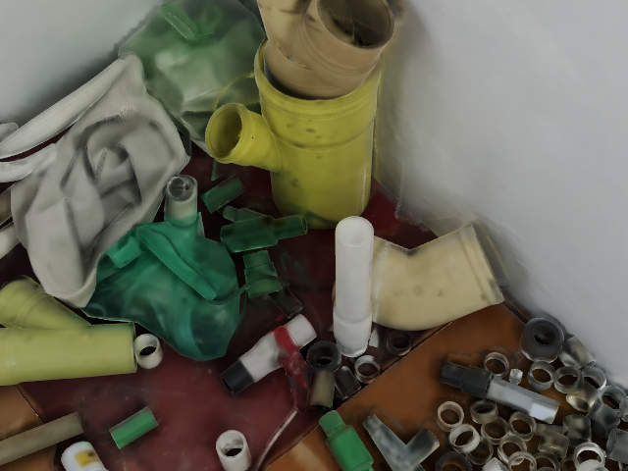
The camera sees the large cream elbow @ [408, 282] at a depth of 81.1 cm.
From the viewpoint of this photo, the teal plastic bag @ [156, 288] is 83.7 cm away.
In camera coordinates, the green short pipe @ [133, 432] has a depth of 79.7 cm.
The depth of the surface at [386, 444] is 76.3 cm.
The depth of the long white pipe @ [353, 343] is 82.3 cm.
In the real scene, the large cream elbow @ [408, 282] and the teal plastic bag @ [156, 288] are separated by 24.4 cm, point to point.
